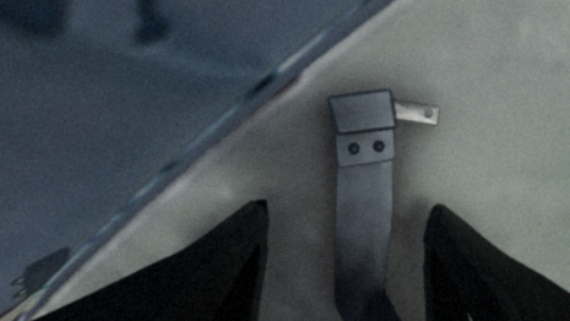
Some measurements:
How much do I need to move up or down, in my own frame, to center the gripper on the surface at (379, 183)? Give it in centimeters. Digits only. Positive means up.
0.5
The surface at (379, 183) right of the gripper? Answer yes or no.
Yes.
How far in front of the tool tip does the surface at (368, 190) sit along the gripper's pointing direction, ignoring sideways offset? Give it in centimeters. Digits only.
1.1
